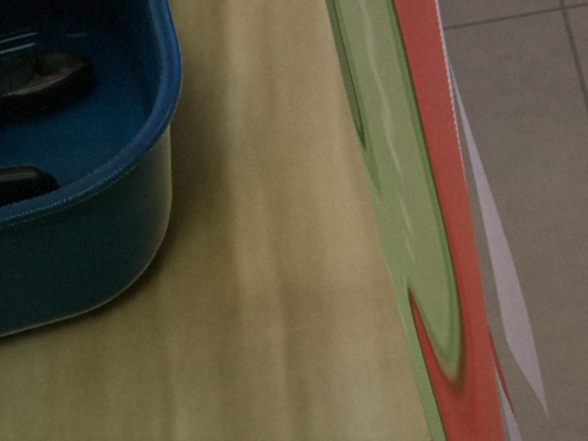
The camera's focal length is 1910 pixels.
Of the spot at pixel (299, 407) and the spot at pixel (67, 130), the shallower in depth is the spot at pixel (299, 407).
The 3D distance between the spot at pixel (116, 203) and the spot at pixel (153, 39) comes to 6.0 cm.
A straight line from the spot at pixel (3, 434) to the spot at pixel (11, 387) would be 1.7 cm long.
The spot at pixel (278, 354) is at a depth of 54.8 cm.
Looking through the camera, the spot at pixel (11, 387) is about 55.7 cm away.
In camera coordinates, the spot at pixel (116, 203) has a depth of 53.6 cm.
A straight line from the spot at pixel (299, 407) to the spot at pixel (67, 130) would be 14.5 cm long.
